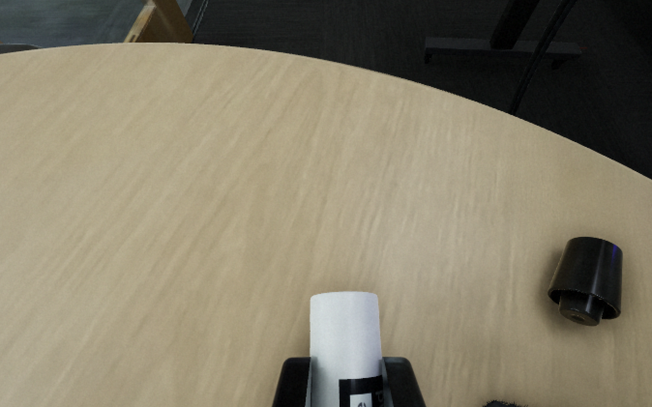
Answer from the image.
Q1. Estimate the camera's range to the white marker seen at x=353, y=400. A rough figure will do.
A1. 6 centimetres

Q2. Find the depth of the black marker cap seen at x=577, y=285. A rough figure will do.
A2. 8 centimetres

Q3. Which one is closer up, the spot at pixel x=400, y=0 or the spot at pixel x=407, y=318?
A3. the spot at pixel x=407, y=318

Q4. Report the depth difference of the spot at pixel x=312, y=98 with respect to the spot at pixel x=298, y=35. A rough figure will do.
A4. -113 centimetres

